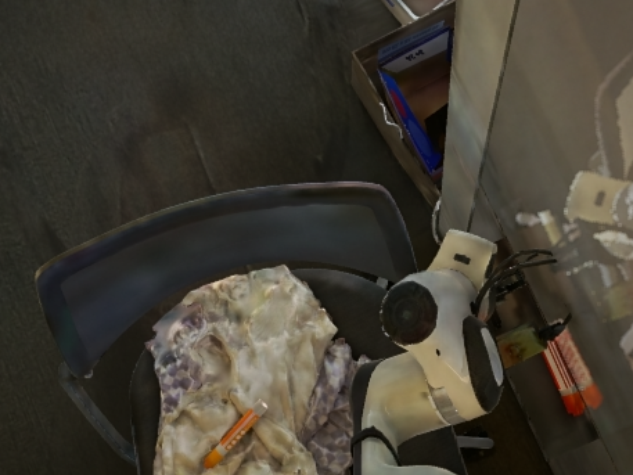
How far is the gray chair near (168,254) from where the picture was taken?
Around 4.9 feet.
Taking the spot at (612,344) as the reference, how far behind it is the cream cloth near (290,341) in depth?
Around 1.8 feet.
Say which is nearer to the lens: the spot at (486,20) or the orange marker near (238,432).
The spot at (486,20).
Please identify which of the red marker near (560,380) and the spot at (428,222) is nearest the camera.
The red marker near (560,380).
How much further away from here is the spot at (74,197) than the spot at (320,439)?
Around 3.0 feet.
